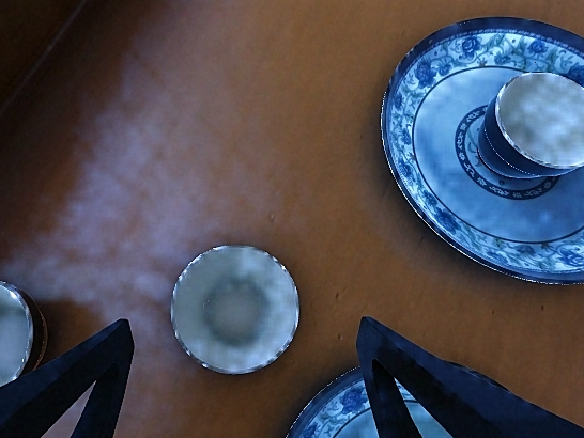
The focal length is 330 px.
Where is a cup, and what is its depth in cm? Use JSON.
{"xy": [232, 331], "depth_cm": 17.9}
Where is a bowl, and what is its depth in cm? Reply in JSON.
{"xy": [558, 119], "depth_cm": 19.5}
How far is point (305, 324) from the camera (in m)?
0.186
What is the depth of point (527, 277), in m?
0.172
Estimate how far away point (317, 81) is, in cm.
22.6
